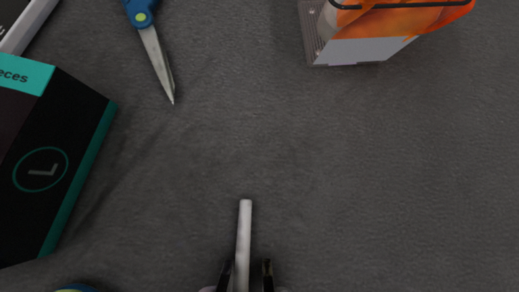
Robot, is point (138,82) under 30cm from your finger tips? Yes.
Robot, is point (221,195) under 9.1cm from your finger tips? Yes.
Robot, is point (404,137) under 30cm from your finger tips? Yes.
